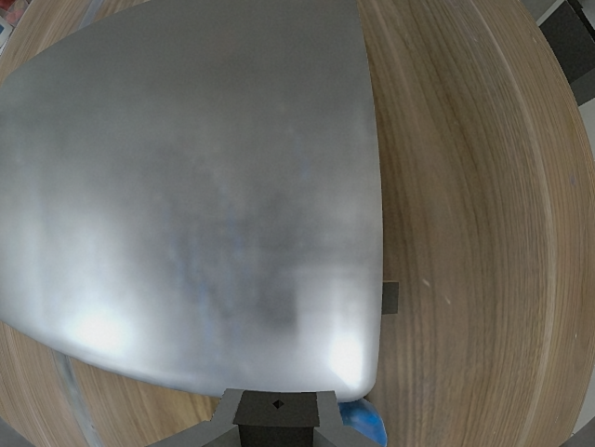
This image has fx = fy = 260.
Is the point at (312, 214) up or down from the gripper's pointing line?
It's up.

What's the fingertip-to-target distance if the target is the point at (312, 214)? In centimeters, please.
Around 6.8 cm to the point at (312, 214).

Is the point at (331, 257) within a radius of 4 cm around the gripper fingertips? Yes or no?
no

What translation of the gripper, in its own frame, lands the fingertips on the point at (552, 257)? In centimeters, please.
Shift 18.3 cm to the right, 3.1 cm up and 5.7 cm forward.

